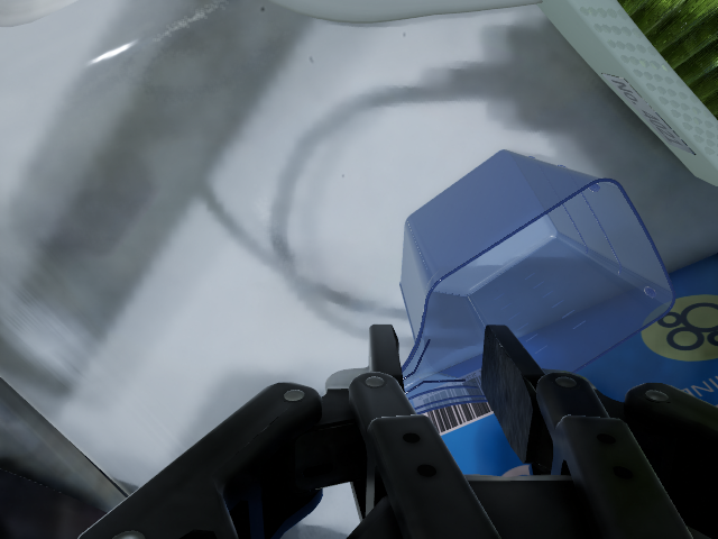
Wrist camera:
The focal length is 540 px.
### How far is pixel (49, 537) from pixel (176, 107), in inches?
8.0 inches.

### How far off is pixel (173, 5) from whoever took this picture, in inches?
7.1 inches.

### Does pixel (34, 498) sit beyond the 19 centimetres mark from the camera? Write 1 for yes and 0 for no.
1

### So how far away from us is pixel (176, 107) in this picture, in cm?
19.3 centimetres.

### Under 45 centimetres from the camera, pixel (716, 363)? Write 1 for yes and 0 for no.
1

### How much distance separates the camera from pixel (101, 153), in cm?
19.8 centimetres.

